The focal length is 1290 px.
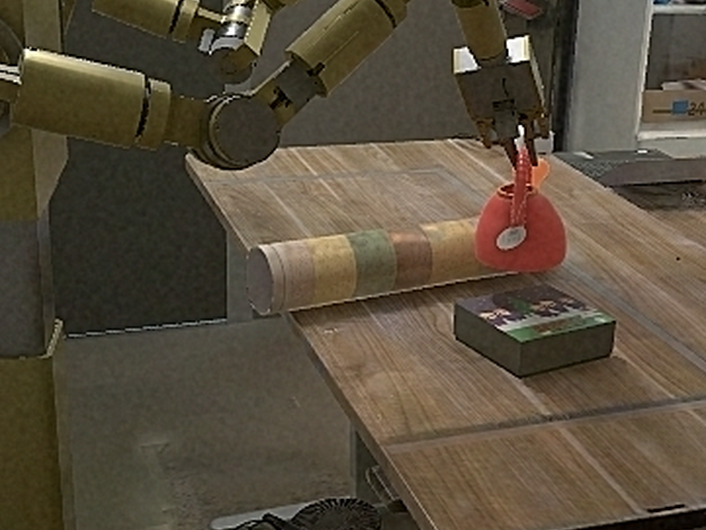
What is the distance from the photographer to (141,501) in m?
2.999

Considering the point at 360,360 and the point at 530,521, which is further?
the point at 360,360

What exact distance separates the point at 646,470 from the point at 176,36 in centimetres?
109.2

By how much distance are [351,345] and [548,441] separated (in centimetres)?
34.7

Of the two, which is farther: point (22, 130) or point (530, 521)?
point (22, 130)

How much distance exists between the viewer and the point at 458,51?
1555mm

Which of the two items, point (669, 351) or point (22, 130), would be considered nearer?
point (22, 130)

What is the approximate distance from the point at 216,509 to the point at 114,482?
0.917 feet

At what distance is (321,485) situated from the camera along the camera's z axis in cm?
308.2

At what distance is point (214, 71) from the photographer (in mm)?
2085

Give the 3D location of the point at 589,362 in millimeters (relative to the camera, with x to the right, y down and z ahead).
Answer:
(310, 128, 1676)

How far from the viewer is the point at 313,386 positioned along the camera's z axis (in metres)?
3.601

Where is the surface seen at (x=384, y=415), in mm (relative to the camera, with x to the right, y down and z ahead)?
(37, 179, 1520)

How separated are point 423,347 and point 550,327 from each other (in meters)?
0.175

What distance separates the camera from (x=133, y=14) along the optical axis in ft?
6.790

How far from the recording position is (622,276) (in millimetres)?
1982

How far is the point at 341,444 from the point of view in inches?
129.10
